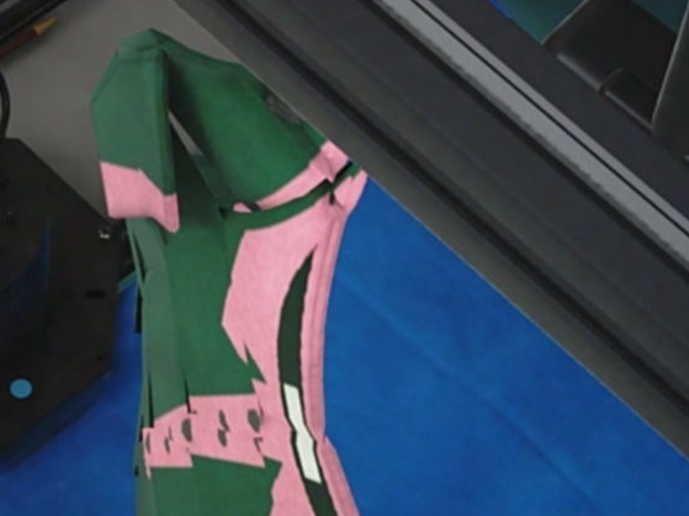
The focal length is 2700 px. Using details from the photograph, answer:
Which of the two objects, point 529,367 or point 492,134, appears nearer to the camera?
point 492,134

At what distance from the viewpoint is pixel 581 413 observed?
1506 millimetres

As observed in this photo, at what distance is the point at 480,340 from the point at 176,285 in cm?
52.3

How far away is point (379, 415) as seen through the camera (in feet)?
4.887

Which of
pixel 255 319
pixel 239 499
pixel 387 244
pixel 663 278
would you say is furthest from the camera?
pixel 387 244

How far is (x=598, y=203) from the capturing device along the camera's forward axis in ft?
1.083

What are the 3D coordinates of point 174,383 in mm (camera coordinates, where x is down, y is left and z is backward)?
(49, 66, -1046)

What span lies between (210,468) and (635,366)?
27.69 inches

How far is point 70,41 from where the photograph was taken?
160.8 cm

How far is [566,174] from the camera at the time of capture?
0.332 m

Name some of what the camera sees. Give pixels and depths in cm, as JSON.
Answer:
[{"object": "short-sleeved garment", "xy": [265, 206], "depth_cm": 92.4}]

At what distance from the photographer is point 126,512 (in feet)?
4.716

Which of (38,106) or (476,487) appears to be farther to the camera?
(38,106)

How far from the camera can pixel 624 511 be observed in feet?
4.839

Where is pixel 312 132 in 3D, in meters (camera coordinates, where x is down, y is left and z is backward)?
(-0.041, 0.010, -0.878)

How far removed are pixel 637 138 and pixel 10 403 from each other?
1111mm

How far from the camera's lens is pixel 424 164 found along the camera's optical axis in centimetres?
34.1

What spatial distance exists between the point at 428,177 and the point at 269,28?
0.097 feet
